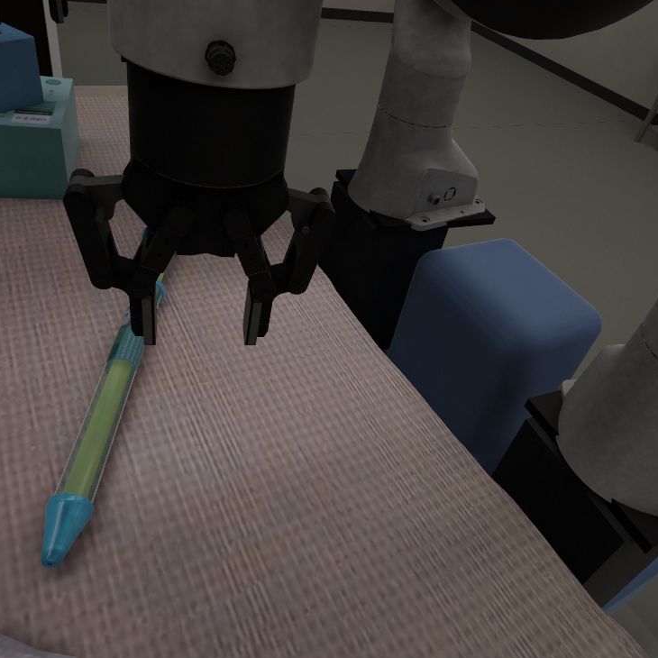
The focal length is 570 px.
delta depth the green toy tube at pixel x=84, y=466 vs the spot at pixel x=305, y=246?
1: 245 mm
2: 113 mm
2
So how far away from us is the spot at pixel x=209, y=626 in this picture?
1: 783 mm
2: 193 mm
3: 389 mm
3
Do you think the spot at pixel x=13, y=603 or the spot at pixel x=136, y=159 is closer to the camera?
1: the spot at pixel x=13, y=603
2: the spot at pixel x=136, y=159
2
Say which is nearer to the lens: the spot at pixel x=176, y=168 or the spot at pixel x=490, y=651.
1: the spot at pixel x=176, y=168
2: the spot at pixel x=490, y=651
1
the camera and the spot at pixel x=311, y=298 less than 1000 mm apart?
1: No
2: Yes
2
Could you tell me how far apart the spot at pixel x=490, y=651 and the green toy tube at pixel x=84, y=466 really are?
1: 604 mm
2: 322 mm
2
